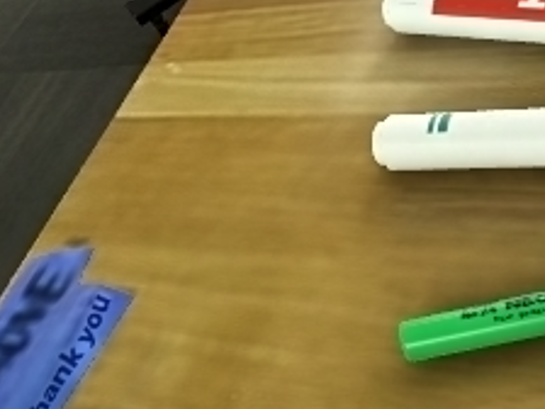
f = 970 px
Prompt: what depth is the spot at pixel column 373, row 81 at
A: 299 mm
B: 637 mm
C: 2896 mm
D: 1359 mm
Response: A

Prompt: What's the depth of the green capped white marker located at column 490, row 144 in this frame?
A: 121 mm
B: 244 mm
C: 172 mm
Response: B

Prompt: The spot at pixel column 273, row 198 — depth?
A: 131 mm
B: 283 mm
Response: B

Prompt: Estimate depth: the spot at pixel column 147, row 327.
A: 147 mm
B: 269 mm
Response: B

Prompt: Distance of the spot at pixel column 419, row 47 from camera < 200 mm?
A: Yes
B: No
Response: B

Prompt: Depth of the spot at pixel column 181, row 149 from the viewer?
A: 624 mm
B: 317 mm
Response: B

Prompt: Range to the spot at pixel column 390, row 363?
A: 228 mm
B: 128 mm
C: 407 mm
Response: A

